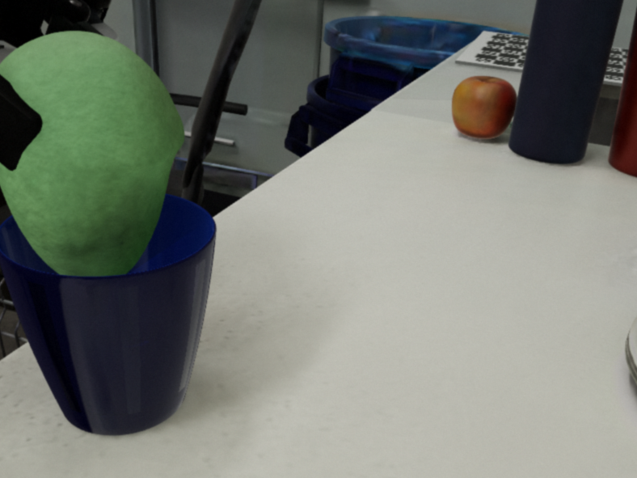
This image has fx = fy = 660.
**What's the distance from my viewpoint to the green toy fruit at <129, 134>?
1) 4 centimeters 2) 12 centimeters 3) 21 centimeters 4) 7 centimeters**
3

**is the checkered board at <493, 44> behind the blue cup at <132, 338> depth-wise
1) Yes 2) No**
1

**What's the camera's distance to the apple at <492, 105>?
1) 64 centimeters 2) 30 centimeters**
1

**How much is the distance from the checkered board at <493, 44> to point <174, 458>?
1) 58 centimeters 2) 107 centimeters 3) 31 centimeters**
2

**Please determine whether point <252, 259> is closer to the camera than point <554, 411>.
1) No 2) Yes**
1

